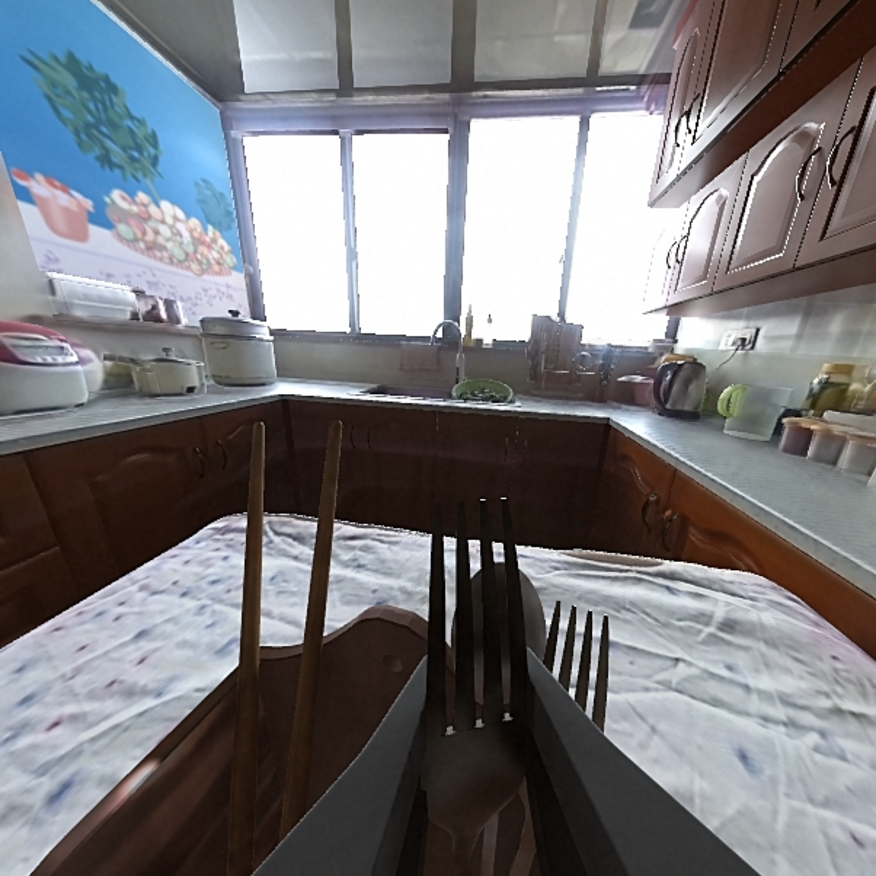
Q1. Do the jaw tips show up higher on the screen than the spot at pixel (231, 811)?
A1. Yes.

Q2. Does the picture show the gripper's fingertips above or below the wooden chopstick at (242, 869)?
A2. Above.

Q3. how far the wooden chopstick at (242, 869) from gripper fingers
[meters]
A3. Approximately 0.130 metres.

